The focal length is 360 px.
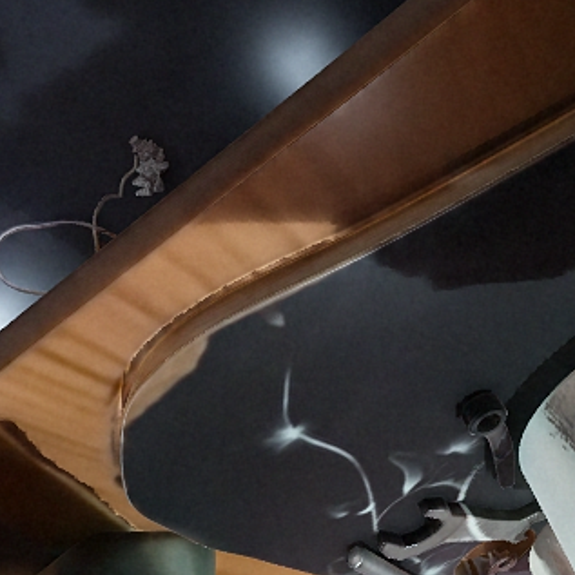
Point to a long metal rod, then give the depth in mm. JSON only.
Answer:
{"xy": [358, 559], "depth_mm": 180}

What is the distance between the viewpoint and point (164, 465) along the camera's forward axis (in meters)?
0.13

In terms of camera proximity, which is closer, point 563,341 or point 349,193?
point 349,193

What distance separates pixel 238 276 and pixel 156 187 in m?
0.76

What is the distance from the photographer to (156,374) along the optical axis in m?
0.11

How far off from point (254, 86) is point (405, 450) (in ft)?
2.47

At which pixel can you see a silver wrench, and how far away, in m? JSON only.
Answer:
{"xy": [508, 521], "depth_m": 0.191}

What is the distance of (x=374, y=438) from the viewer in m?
0.14

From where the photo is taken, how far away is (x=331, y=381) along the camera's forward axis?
118 millimetres

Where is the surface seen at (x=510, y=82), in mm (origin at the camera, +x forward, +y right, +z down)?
(79, 60, -54)

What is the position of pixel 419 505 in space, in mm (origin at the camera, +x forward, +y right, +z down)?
(173, 70, 104)

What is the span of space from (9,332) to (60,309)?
2.3 cm

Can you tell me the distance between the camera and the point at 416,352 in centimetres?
11.5

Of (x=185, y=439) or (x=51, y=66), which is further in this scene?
(x=51, y=66)

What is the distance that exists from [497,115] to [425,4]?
0.108 ft

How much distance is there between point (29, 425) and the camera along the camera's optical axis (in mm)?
136

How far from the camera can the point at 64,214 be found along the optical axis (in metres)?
0.87

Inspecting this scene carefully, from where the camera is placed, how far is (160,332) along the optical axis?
11.9 cm
